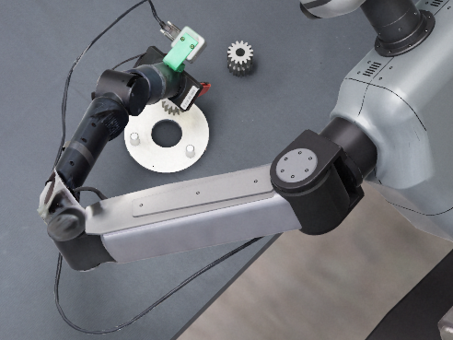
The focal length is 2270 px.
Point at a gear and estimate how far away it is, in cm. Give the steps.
Position in the image: (236, 62)
Endpoints: (240, 43), (240, 70)
Size in the image = 70 − 43 = 27 px
Physical size ≈ 4.3 cm
Distance = focal length × physical size ÷ size in the image = 2270 × 4.3 ÷ 27 = 361.5 cm
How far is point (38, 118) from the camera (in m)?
3.717
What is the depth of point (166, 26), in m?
3.551
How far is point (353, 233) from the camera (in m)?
4.569
